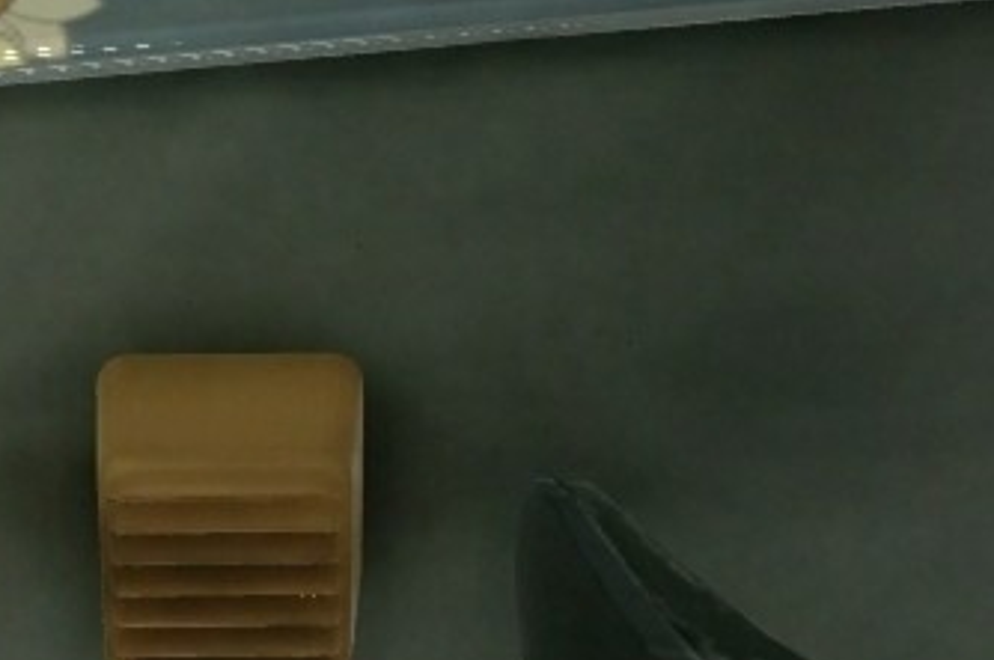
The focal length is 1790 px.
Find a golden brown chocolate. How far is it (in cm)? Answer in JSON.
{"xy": [212, 438], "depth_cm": 14.5}
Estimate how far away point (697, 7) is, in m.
0.13
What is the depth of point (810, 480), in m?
0.16
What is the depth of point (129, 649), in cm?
14.6
